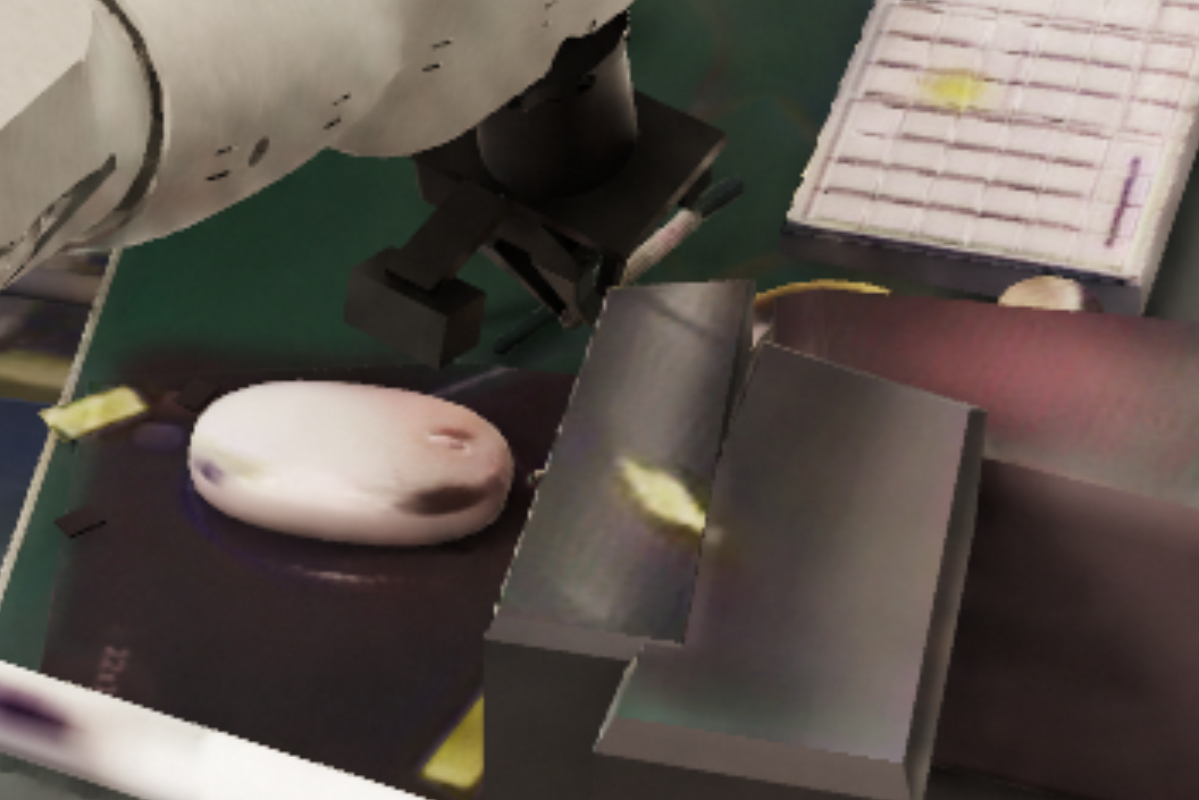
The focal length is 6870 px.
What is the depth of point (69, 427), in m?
2.526
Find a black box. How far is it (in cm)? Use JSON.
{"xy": [941, 600], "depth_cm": 224.4}
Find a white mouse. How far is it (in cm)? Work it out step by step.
Pixel: (291, 474)
Edges: (190, 443), (510, 483)
Size in the image = sqrt((510 - 190)^2 + (483 - 443)^2) = 322 px
True size: about 11.6 cm
Distance = focal length * true size / size in the image = 6870 * 11.6 / 322 = 247.5 cm
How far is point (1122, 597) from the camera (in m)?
2.342
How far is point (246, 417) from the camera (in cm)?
249.6
